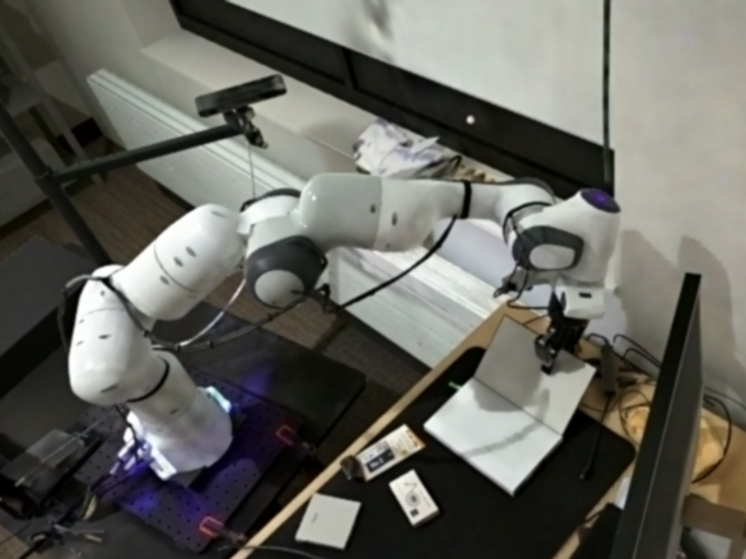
the flat white card box at [321, 525] real width ... 0.3 feet.
camera range to the flat packaging at [406, 443] ... 4.5 feet.
distance between the flat white card box at [321, 525] and the monitor at [640, 529] ... 2.2 feet.
the monitor at [640, 529] z distance from camera ... 2.6 feet.
